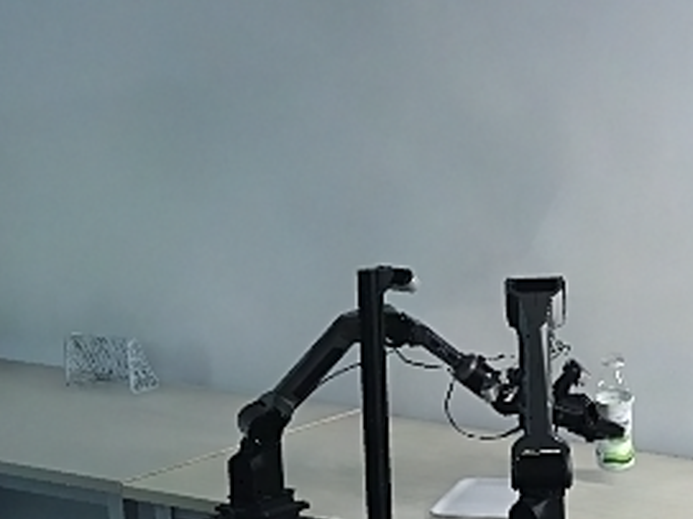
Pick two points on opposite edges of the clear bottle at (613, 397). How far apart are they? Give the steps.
Physical size ≈ 22.5 cm
Opposite edges: (613, 350), (613, 472)
Size in the image = 472 - 350 = 122 px
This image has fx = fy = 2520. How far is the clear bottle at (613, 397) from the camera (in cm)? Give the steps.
Distance from the camera = focal length * physical size / size in the image = 2520 * 22.5 / 122 = 464.8 cm
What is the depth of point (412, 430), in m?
5.058
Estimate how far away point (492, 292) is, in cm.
497.4
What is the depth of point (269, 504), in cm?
437.6
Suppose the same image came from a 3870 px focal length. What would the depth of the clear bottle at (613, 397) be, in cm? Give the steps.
Distance from the camera = focal length * physical size / size in the image = 3870 * 22.5 / 122 = 713.7 cm
